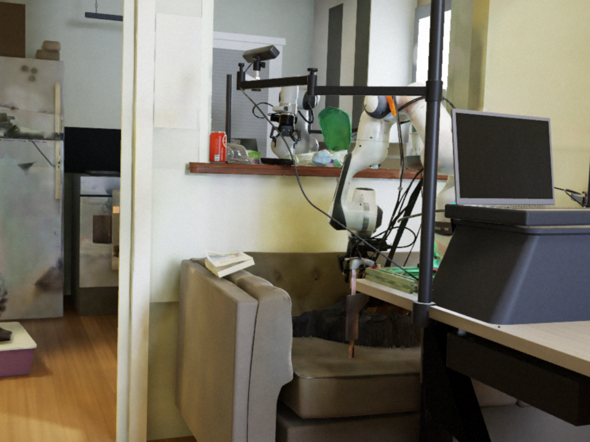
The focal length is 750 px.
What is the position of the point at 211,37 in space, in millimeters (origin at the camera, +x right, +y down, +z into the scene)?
(-316, -699, 2871)

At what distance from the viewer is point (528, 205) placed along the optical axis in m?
1.898

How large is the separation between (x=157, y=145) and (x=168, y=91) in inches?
8.10

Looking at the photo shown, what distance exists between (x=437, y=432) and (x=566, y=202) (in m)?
1.662

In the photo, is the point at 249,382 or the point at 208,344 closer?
the point at 249,382

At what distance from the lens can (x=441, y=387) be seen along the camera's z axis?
2.245 m

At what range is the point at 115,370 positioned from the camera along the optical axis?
3.846 metres

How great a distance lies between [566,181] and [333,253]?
1.302m

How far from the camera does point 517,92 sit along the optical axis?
3397mm

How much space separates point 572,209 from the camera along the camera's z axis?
1823 mm

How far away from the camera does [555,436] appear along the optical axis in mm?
2598

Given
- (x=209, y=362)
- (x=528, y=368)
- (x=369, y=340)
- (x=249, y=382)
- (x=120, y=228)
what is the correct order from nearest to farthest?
1. (x=528, y=368)
2. (x=249, y=382)
3. (x=209, y=362)
4. (x=369, y=340)
5. (x=120, y=228)

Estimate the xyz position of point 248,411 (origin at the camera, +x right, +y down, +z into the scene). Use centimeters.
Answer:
(-13.4, 55.1, 217.8)

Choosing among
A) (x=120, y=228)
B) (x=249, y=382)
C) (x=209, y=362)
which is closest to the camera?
(x=249, y=382)

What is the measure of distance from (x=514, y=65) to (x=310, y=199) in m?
1.151

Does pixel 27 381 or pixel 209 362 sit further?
pixel 27 381

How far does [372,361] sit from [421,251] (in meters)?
0.678

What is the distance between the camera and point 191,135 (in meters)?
2.884

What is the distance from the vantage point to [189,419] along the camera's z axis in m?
2.700

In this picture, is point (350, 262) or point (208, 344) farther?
point (208, 344)

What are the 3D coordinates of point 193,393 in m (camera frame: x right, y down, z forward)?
(-0.353, 0.605, 2.642)

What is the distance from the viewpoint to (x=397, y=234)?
91.44 inches

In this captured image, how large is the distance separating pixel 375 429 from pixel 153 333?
1.000 metres
